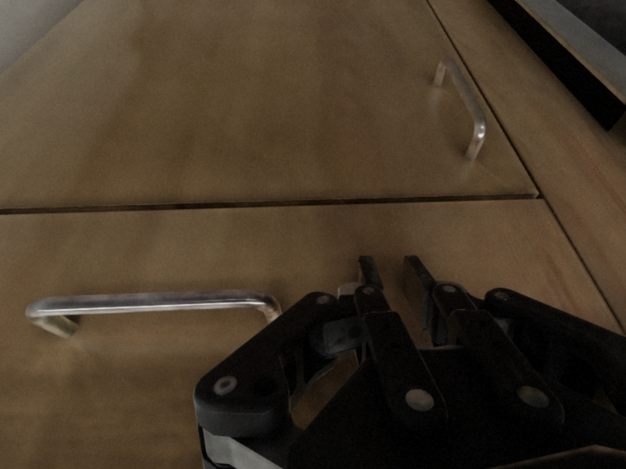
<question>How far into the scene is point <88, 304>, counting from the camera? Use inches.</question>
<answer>5.6 in</answer>
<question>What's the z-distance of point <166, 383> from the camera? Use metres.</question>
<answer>0.155 m</answer>
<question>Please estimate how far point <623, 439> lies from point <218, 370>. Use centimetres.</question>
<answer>9.3 cm</answer>
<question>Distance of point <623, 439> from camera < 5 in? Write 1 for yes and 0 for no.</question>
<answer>1</answer>
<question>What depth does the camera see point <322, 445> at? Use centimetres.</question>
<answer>7.0 cm</answer>
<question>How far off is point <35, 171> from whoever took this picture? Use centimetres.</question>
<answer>24.1 cm</answer>
